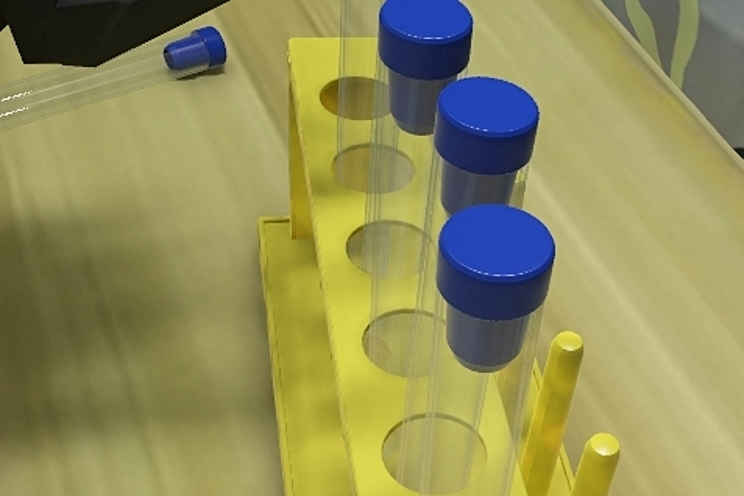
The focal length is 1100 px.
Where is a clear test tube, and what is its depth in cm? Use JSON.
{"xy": [476, 407], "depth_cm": 16.2}
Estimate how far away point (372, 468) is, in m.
0.224
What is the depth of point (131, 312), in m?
0.358
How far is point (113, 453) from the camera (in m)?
0.320
